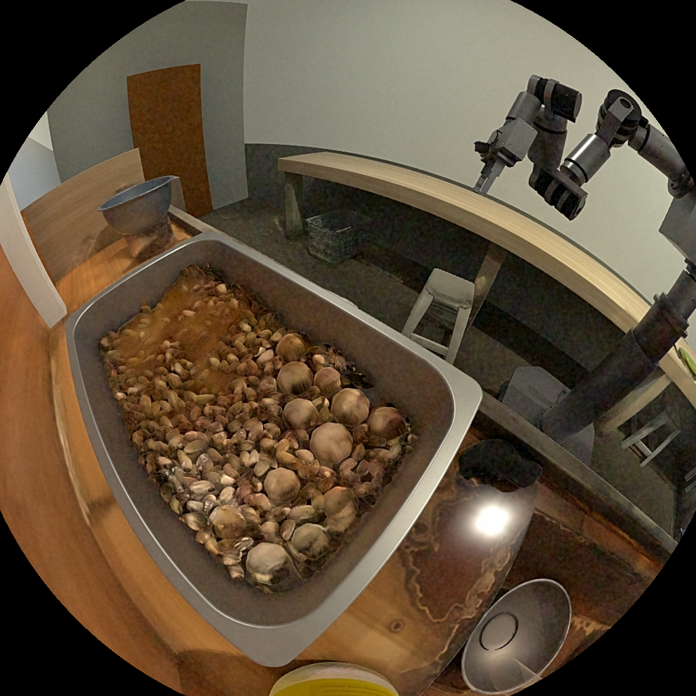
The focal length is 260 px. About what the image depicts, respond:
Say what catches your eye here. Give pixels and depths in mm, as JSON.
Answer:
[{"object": "metal mixing bowl", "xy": [145, 198], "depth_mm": 475}, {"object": "grey stool", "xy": [438, 285], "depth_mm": 1286}]

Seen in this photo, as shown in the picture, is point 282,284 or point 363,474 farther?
point 282,284

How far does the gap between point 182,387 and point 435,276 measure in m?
1.32

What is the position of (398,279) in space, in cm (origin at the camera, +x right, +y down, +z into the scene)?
(40.5, -54.7, 204.6)

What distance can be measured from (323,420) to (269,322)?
17.6 cm

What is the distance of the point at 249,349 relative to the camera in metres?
0.36

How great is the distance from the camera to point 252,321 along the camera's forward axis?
0.39 meters

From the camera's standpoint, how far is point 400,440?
0.30 m

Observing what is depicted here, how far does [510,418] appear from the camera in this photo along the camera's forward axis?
337 mm

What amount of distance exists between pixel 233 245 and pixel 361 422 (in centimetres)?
34.3

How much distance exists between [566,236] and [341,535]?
2.06m

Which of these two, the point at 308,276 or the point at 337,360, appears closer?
the point at 337,360

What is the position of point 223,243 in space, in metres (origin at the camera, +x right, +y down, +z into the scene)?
(-0.212, -0.178, 0.394)

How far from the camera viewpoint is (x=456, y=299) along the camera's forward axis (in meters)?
1.22

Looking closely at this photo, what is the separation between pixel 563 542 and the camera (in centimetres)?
26.0

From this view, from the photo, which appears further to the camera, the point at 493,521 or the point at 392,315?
the point at 392,315

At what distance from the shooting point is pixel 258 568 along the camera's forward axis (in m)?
0.17

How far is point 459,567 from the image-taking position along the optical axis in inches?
9.29
